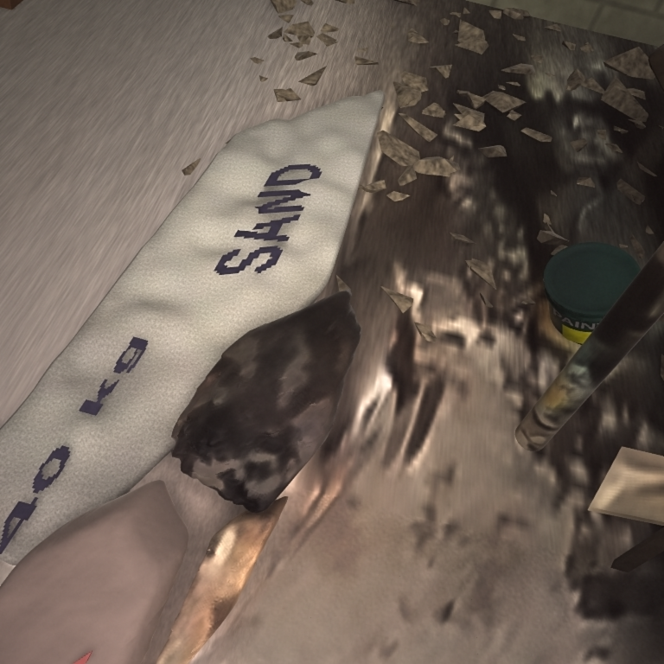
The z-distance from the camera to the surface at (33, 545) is 0.88 meters.
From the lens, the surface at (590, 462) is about 1.18 meters away.
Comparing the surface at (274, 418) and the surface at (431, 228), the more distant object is the surface at (431, 228).
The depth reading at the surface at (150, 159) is 1.49 meters.
